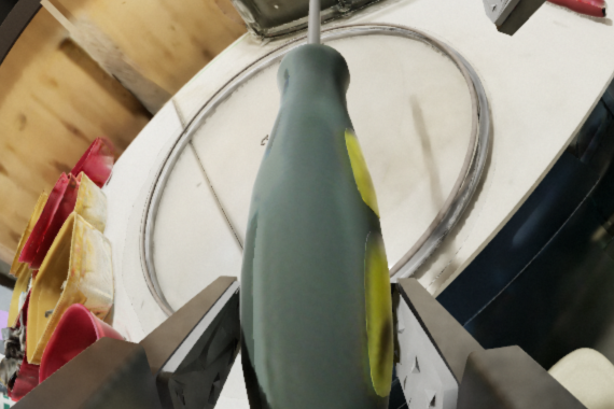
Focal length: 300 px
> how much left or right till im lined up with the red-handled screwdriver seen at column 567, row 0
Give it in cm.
Looks like 28.0 cm to the right.
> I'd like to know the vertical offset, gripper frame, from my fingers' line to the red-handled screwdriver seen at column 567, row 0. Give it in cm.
Approximately 26.4 cm up.
